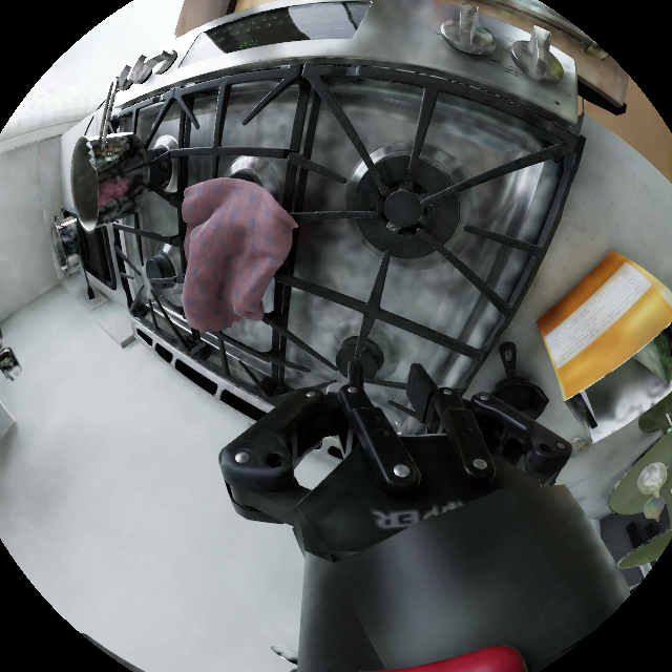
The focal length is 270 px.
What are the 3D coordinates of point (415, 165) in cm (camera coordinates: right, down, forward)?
(7.1, -15.3, 20.2)

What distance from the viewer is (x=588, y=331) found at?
17.5cm

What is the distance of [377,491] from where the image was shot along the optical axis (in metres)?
0.067

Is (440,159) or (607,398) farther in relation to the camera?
(440,159)

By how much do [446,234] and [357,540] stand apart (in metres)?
0.277

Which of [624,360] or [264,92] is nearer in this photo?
[624,360]

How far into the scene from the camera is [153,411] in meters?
0.491

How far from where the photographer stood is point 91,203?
320mm

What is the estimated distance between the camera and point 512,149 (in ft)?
0.655

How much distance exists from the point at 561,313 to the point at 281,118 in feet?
1.380

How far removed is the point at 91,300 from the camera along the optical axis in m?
0.683

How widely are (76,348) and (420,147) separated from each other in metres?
0.950

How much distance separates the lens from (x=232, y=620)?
8.83 inches

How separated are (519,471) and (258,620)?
458 millimetres

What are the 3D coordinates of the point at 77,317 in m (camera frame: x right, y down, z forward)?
(-0.907, -0.064, 0.638)

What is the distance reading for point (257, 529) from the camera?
14.35 inches

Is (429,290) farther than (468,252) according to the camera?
Yes
